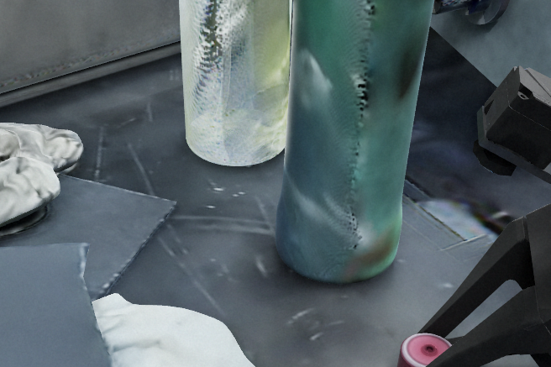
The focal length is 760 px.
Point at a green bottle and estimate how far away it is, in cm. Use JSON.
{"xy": [365, 34], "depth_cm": 32.5}
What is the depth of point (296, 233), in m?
0.403
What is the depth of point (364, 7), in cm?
31.7
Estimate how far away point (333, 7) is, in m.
0.322
